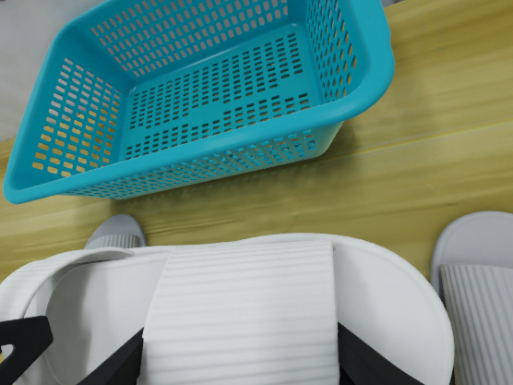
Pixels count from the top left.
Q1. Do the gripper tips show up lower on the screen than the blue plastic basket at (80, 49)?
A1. Yes.

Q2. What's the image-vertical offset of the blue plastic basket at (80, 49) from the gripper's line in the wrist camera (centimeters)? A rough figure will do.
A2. That's 17 cm up, gripper frame.

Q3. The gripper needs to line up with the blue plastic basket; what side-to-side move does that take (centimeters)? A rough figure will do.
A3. My estimate is 21 cm left.

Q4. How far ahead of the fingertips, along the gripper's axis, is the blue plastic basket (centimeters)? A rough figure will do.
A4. Something like 30 cm.

